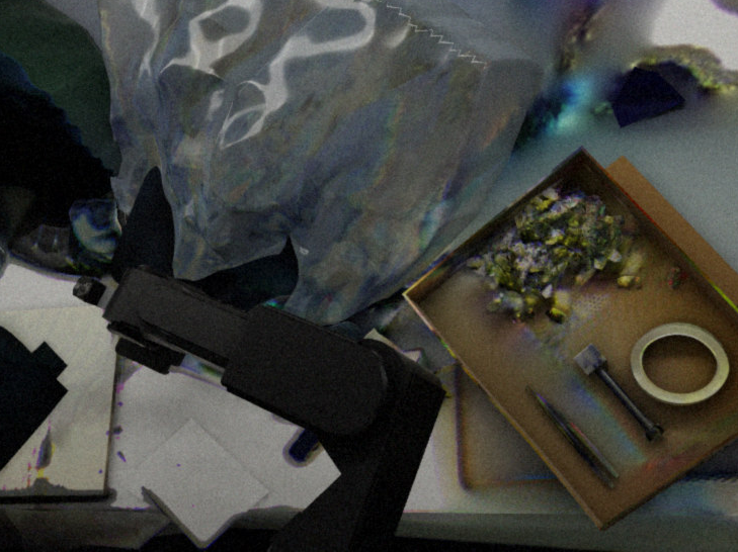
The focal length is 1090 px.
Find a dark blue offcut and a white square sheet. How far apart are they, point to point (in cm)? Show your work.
Dark blue offcut: pixel (635, 96), depth: about 133.5 cm
White square sheet: pixel (201, 469), depth: about 126.8 cm
Difference across the image: about 68.5 cm
Depth difference = 133.5 - 126.8 = 6.7 cm
Straight-line distance = sqrt(difference across the image^2 + depth difference^2) = sqrt(68.5^2 + 6.7^2) = 68.8 cm
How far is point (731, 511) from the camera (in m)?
1.154
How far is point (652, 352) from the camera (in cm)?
120.0
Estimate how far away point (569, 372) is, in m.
1.220
